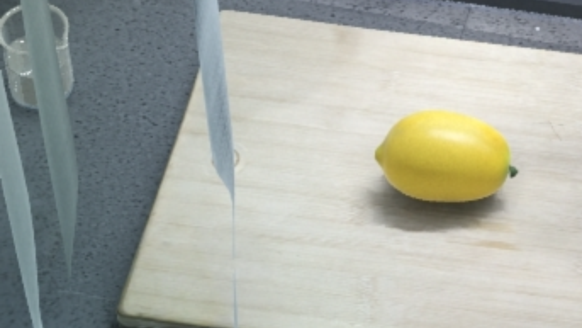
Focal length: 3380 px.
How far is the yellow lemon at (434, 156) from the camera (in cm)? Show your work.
Physical size ≈ 8.9 cm
Endpoints: (375, 156), (510, 156)
Apparent size = 510 - 375 = 135 px
Depth = focal length * physical size / apparent size = 3380 * 8.9 / 135 = 222.8 cm
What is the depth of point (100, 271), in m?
2.22
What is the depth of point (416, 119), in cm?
219.4
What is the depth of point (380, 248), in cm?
220.1
